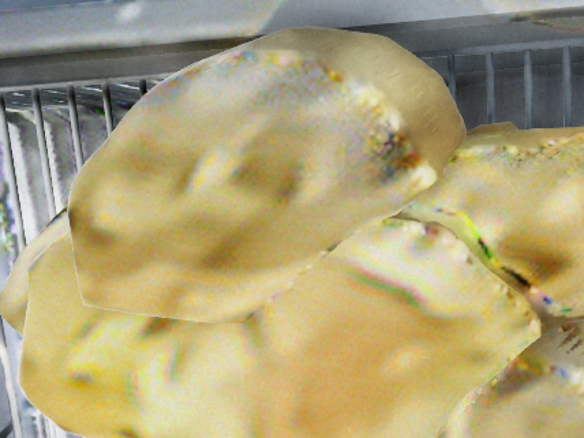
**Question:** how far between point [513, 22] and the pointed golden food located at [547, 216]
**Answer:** Around 2.2 in.

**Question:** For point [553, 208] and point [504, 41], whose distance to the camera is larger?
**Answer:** That would be point [504, 41].

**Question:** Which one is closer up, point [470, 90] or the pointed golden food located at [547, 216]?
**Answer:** Should be the pointed golden food located at [547, 216].

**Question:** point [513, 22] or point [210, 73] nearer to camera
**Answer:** I'd say point [210, 73].

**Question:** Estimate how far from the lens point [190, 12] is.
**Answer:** That's 8.3 in.

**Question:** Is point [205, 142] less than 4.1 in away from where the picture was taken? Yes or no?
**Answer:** No

